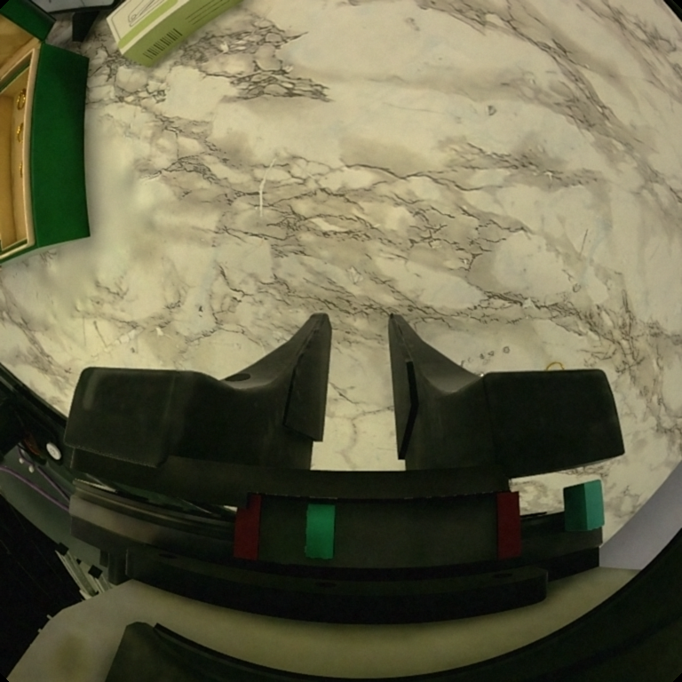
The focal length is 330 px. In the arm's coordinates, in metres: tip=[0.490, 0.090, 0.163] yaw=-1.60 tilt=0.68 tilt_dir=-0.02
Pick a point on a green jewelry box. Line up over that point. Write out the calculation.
Green jewelry box: at (53, 172)
Going straight down, the gripper lands at: (362, 280)
Gap right in the image: about -0.222 m
Gap up in the image: about 0.111 m
Image right, in the arm's axes = (cos(yaw), sin(yaw)) = (cos(-1.60), sin(-1.60)) = (-0.029, -1.000)
Image up, in the arm's axes = (-sin(yaw), cos(yaw)) = (1.000, -0.029)
Move = gap right * image right + gap up * image up = -0.222 * (-0.029, -1.000) + 0.111 * (1.000, -0.029) = (0.117, 0.219) m
Goal = tip + move = (0.490, 0.090) + (0.117, 0.219) = (0.607, 0.309) m
Length of the move = sqrt(0.117^2 + 0.219^2) = 0.248 m
Already lined up (within 0.02 m)? 0.248 >= 0.02, so no
